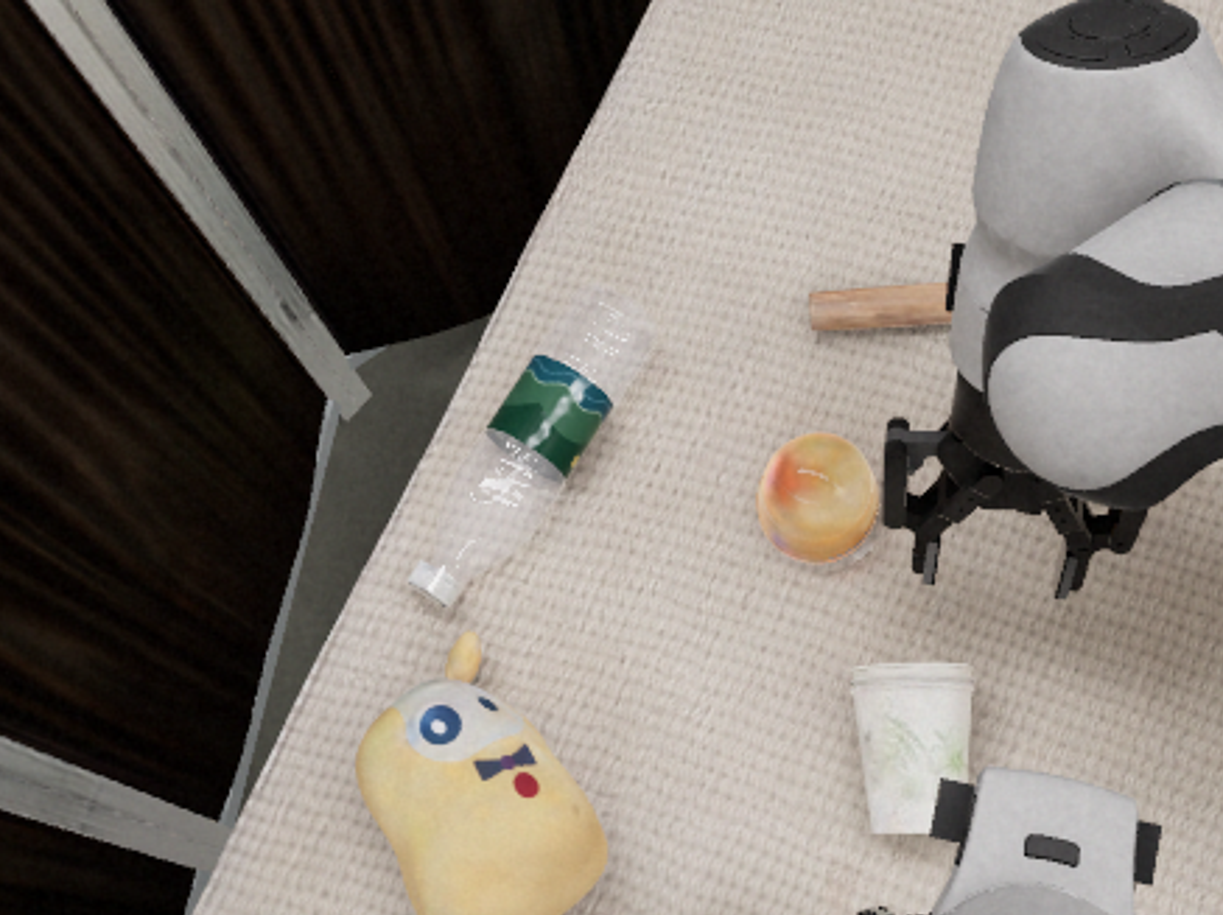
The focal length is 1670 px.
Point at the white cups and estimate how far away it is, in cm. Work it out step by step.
Position in the image: (896, 737)
Edges: (912, 682), (912, 833)
Size in the image = 833 - 682 = 151 px
Real size ≈ 8.3 cm
Distance from the camera = focal length · real size / size in the image = 1670 · 8.3 / 151 = 91.8 cm
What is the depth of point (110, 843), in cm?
145.4
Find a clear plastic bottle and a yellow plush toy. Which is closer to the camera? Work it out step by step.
Clear plastic bottle: pixel (566, 393), depth ≈ 102.1 cm
Yellow plush toy: pixel (474, 880), depth ≈ 90.4 cm
Depths: 90.4 < 102.1
Answer: yellow plush toy
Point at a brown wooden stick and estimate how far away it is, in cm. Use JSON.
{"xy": [843, 314], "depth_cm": 105.5}
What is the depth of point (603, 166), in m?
1.14
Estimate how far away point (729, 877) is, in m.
0.98
